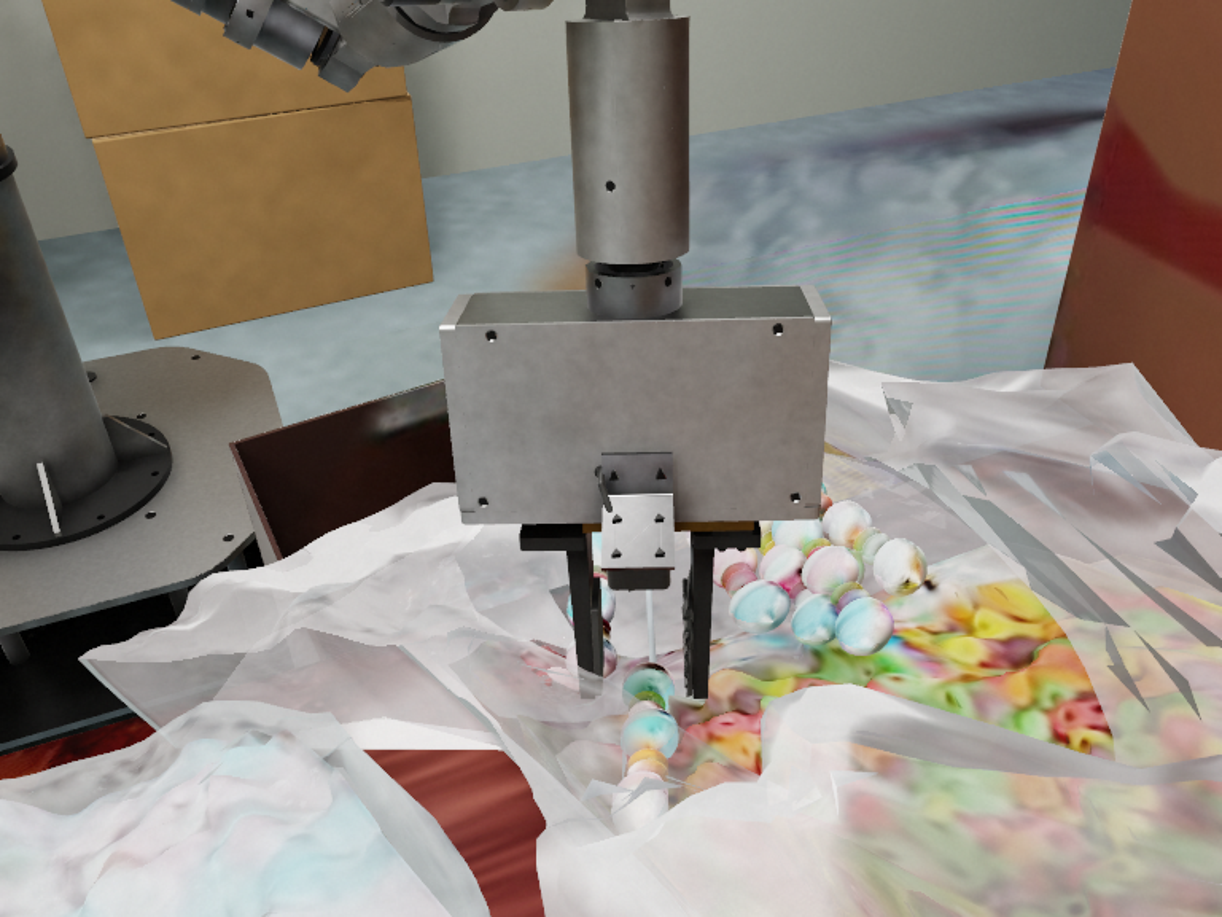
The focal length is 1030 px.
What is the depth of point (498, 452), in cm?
39.4
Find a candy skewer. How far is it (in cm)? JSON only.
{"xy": [856, 608], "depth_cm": 48.9}
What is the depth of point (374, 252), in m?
2.22
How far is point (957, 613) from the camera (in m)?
0.54
